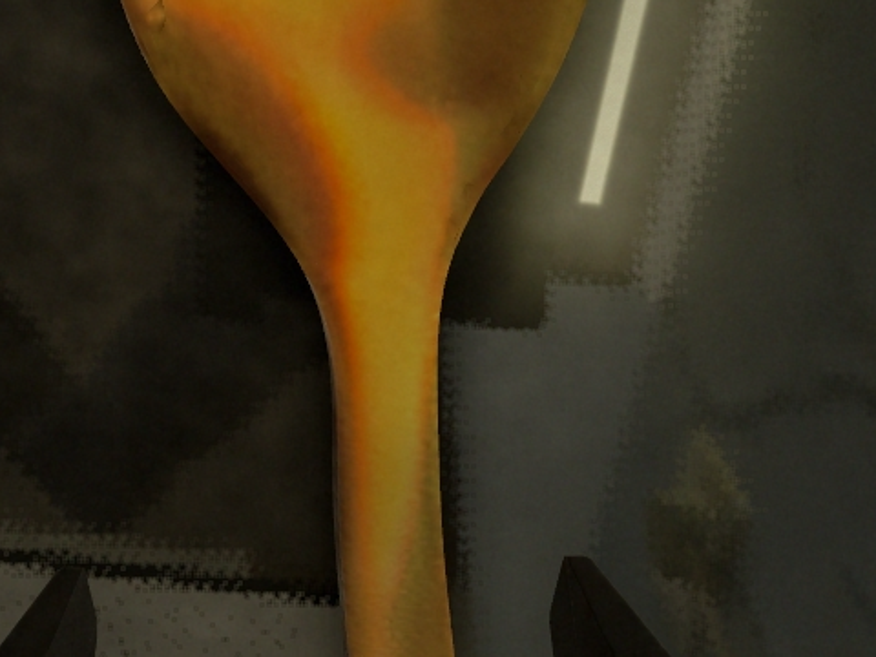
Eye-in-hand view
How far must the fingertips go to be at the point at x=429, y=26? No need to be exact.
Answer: 8 centimetres
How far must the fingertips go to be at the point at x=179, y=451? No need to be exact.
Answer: 7 centimetres
